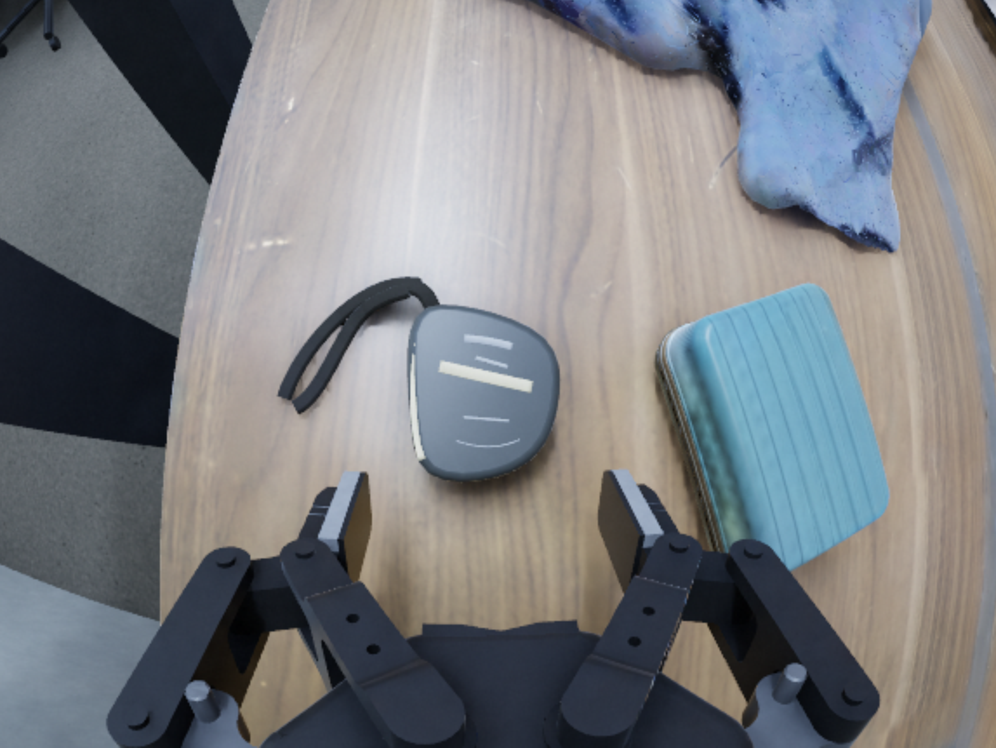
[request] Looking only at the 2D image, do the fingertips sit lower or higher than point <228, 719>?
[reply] In the 2D image, the fingertips appear higher than point <228, 719>.
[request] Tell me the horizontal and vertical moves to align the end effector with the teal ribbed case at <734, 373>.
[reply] Move 9.4 cm right and 2.9 cm up to align with the teal ribbed case at <734, 373>.
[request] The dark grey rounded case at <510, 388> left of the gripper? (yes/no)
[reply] No.
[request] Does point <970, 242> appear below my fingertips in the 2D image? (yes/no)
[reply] No.
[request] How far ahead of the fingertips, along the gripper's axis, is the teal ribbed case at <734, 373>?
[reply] It's 3.0 cm.
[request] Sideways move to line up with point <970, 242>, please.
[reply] Something like 34.8 cm right.
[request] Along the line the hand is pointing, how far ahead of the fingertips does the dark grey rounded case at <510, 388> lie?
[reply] Something like 4.7 cm.
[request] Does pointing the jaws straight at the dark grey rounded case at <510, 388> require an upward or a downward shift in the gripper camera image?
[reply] Direction: up.
